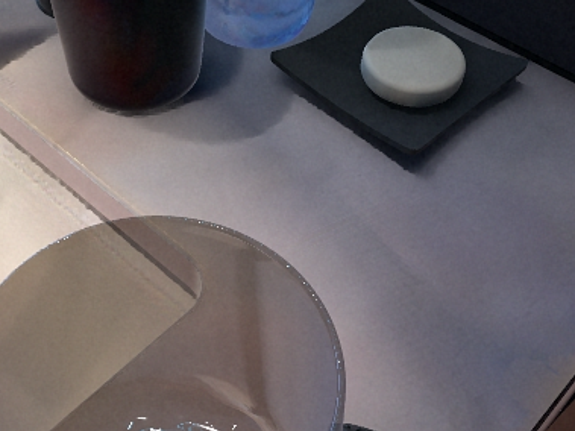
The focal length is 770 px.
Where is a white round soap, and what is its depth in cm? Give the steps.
Location: (390, 62)
Endpoints: (361, 66), (465, 66)
Apparent size = 465 − 361 = 104 px
True size ≈ 4.4 cm
Distance = focal length × true size ÷ apparent size = 770 × 4.4 ÷ 104 = 32.6 cm
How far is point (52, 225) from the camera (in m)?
0.36
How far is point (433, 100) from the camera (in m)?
0.32
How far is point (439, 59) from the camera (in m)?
0.33
